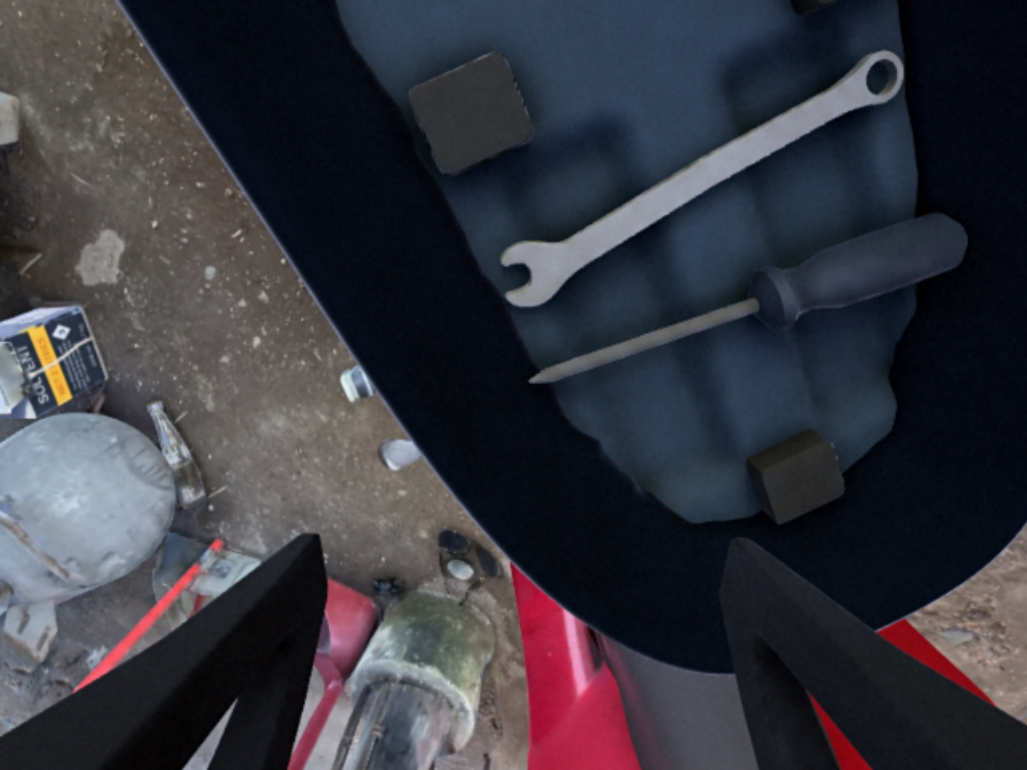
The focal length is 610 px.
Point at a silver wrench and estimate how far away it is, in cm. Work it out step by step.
Location: (570, 255)
Endpoints: (529, 272), (903, 72)
Size in pixels = √((903 - 529)² + (272 - 72)²) = 424 px
Actual size ≈ 13.7 cm
Depth = focal length × actual size / size in pixels = 610 × 13.7 / 424 = 19.7 cm
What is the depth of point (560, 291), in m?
0.214
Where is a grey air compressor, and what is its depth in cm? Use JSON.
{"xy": [16, 546], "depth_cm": 94.8}
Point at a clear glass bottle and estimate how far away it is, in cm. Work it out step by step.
Location: (182, 462)
Endpoints: (159, 401), (196, 505)
Size in pixels = √((196 - 159)² + (505 - 401)²) = 110 px
Actual size ≈ 23.4 cm
Depth = focal length × actual size / size in pixels = 610 × 23.4 / 110 = 129.8 cm
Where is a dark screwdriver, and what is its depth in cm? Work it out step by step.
Location: (896, 249)
Endpoints: (529, 378), (965, 235)
Size in pixels = √((965 - 529)² + (378 - 235)²) = 459 px
Actual size ≈ 14.8 cm
Depth = focal length × actual size / size in pixels = 610 × 14.8 / 459 = 19.7 cm
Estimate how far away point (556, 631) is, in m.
0.710
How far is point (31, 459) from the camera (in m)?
1.001
